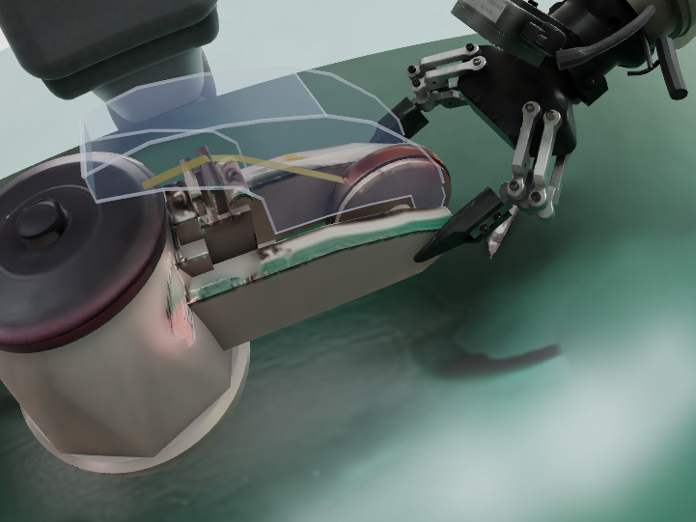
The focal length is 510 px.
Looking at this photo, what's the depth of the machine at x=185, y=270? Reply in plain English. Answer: Roughly 9.5 inches from the viewpoint.
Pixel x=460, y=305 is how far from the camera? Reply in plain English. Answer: Roughly 14.9 inches from the viewpoint.
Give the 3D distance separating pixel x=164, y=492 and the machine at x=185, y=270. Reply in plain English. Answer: Roughly 6.8 inches.
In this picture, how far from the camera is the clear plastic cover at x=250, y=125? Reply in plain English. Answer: I'd estimate 8.1 inches.
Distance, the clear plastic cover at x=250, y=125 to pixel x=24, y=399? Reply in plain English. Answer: They're about 6.9 inches apart.
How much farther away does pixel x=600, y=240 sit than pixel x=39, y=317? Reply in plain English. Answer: I'd say 8.7 inches.
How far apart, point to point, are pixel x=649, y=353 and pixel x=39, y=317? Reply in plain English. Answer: 15.4 inches or so.
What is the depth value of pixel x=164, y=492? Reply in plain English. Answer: Somewhere near 12.1 inches.
